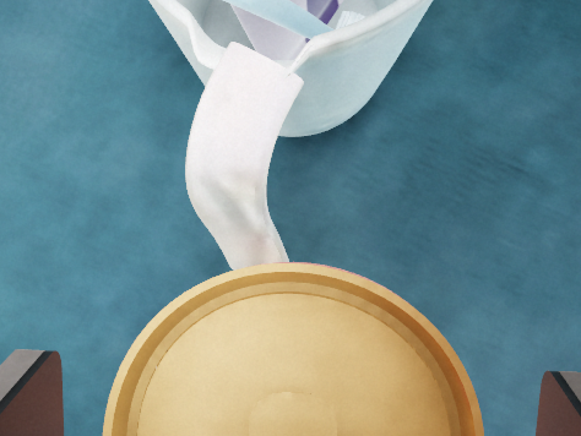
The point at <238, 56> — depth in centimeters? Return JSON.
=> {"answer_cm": 16.6}
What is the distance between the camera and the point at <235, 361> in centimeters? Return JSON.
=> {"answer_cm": 12.6}
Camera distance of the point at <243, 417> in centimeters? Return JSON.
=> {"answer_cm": 12.5}
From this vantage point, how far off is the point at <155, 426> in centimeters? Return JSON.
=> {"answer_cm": 12.5}
